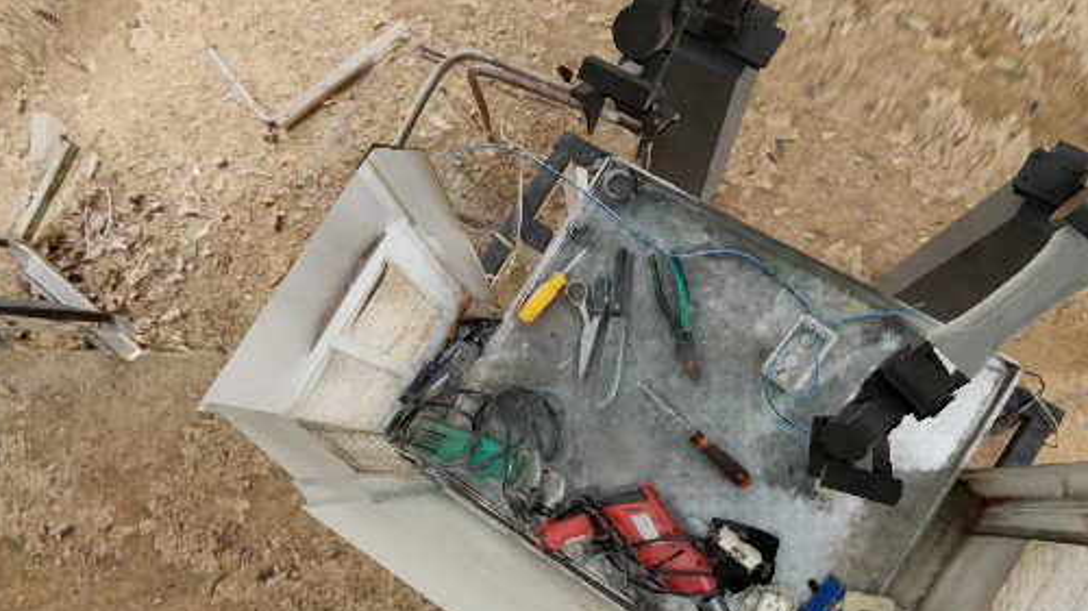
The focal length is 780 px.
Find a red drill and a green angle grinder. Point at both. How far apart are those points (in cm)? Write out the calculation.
Red drill: at (632, 518), depth ≈ 117.7 cm
Green angle grinder: at (464, 442), depth ≈ 120.8 cm
Difference in the image plane ≈ 27.6 cm
Depth difference = 120.8 - 117.7 = 3.1 cm
Straight-line distance = √(difference in the image plane² + depth difference²) = √(27.6² + 3.1²) = 27.8 cm
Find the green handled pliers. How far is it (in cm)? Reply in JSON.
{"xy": [686, 357], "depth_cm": 123.7}
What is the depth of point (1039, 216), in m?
1.187
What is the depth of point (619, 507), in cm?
119.2
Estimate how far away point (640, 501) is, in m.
1.186
